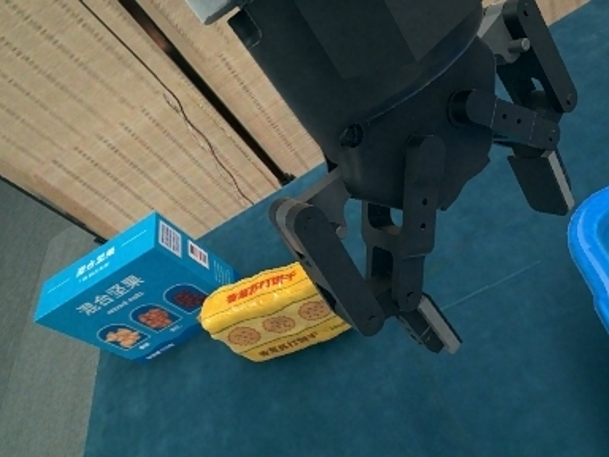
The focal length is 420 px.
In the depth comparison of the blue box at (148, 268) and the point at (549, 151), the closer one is the point at (549, 151).
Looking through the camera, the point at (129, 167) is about 105 cm away.
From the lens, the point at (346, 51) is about 8 cm away.
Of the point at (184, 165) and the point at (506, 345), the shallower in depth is the point at (506, 345).
